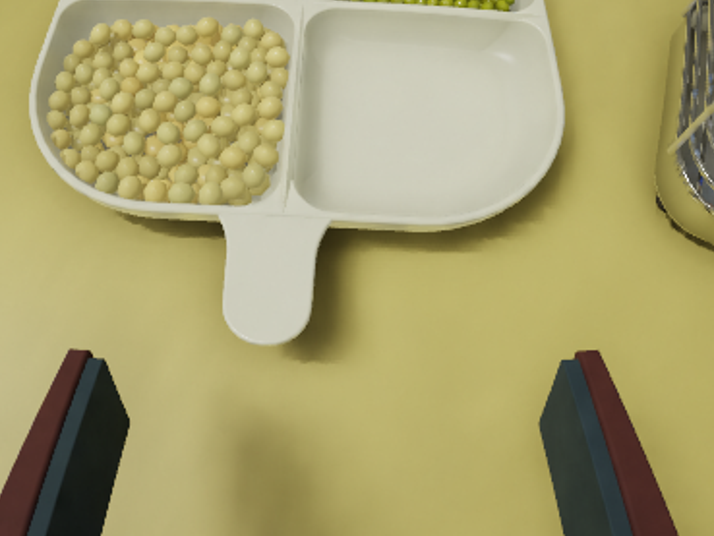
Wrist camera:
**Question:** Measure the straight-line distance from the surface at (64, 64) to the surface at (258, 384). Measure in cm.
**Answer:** 12.0 centimetres

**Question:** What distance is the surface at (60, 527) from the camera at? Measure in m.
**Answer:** 0.080 metres

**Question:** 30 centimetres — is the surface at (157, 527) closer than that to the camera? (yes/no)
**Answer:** yes

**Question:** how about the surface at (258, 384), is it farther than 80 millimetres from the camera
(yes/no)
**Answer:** yes

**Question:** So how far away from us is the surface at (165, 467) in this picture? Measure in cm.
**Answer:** 15.4 centimetres

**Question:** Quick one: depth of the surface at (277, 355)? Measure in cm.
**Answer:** 16.7 centimetres

